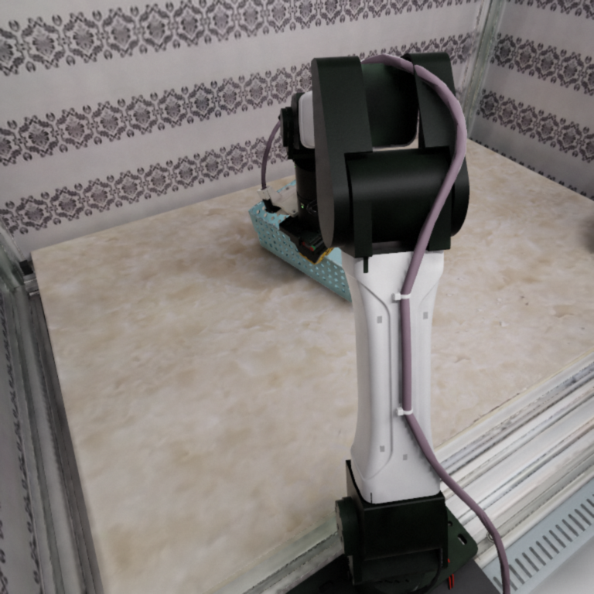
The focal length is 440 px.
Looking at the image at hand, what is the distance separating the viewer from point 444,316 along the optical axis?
710 mm

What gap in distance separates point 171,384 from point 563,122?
1.050m

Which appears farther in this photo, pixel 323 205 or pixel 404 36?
pixel 404 36

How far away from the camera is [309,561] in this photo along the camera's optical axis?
47.7 cm

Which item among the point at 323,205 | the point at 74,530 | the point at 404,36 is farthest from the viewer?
the point at 404,36

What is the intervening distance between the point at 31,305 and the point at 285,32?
2.366 feet

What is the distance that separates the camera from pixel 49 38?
675 millimetres

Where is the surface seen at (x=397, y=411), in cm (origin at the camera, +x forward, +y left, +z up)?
(30.9, -7.1, -8.2)

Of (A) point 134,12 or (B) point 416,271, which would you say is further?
(A) point 134,12

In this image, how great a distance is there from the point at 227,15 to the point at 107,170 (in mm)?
361

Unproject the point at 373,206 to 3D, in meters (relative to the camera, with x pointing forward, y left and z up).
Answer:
(0.273, -0.048, 0.057)

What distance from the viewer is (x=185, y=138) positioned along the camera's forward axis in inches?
34.64

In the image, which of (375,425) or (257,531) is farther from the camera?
(257,531)

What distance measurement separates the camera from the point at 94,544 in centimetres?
47.2

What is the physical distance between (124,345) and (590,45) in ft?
3.622

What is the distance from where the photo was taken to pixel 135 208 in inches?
35.92

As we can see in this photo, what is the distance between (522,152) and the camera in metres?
1.142

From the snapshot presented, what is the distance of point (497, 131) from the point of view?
3.878 ft

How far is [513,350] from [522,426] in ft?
0.427

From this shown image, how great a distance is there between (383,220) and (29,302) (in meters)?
0.779

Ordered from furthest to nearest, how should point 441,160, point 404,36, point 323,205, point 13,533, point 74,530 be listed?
point 404,36, point 74,530, point 13,533, point 323,205, point 441,160

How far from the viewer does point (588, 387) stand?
61.0cm

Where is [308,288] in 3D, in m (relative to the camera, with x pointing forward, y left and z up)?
(0.761, -0.020, 0.014)
